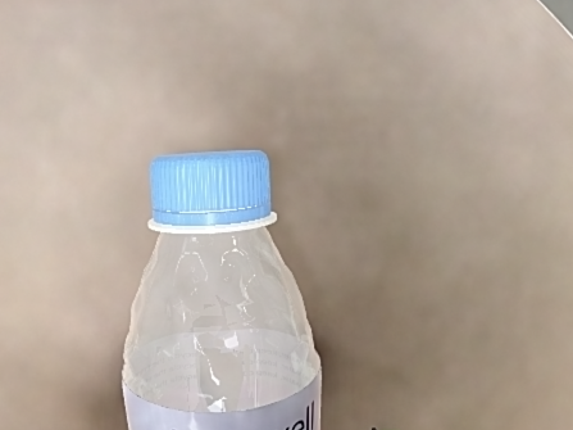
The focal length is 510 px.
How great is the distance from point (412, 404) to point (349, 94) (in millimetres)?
114

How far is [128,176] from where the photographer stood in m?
0.150

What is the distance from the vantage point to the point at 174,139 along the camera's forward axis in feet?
0.494

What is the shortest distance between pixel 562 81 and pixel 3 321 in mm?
215

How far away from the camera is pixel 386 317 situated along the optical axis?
0.564 ft

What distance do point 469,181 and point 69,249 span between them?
0.438ft

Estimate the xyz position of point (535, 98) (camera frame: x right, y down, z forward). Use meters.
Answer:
(0.090, -0.042, 0.167)

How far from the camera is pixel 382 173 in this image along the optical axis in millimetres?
163

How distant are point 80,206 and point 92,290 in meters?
0.028

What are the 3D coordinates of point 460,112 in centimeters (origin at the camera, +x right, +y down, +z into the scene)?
(5.9, -3.4, 16.3)

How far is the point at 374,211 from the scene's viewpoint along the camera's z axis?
0.539ft

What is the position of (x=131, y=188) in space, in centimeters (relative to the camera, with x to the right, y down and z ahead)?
(-4.7, -0.8, 15.1)

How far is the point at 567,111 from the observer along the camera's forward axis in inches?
6.68

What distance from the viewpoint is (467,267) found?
173 millimetres

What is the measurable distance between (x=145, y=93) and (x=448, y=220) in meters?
0.106

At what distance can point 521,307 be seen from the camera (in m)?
0.181

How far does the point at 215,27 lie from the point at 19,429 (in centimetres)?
15.6

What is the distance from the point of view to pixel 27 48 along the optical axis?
13.8 centimetres
